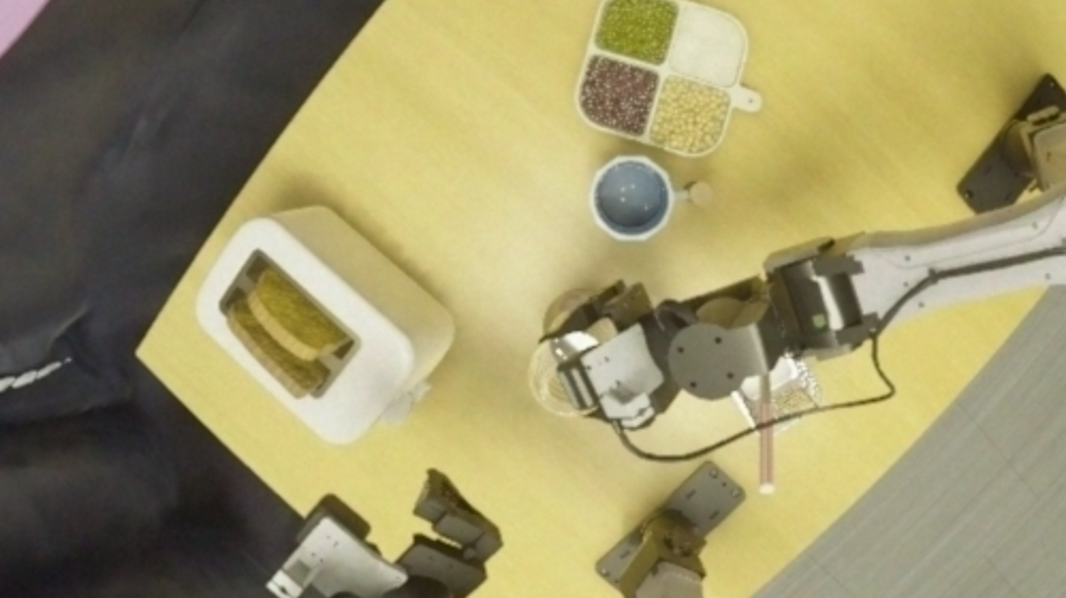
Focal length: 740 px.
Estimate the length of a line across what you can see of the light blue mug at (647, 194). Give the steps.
Real span ≈ 7.3 cm
Endpoints: (627, 156), (664, 224)
Span in the image = √((664 − 627)² + (224 − 156)²) = 77 px
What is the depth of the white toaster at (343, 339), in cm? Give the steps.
Real span ≈ 24.8 cm
Endpoints: (228, 239), (415, 401)
Span in the image = √((415 − 228)² + (401 − 239)²) = 247 px
Distance from the camera = focal length × real span / span in the image = 740 × 24.8 / 247 = 74.3 cm
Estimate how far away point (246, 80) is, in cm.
115.0
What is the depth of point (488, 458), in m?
0.87
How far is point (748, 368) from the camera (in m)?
0.47
